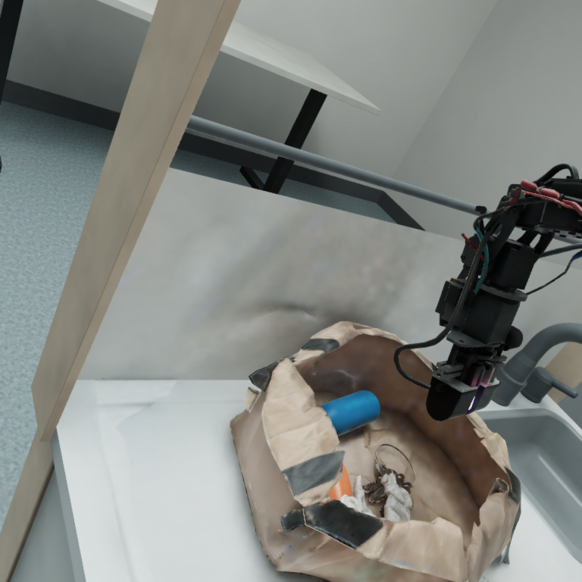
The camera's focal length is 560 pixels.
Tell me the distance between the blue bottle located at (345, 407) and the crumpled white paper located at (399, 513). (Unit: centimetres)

10.7

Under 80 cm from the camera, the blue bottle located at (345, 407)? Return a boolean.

True

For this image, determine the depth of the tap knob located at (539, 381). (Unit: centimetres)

79.7

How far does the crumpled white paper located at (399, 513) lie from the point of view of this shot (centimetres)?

46.3

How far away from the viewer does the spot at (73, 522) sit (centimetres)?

35.9

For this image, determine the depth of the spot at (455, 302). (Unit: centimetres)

44.1

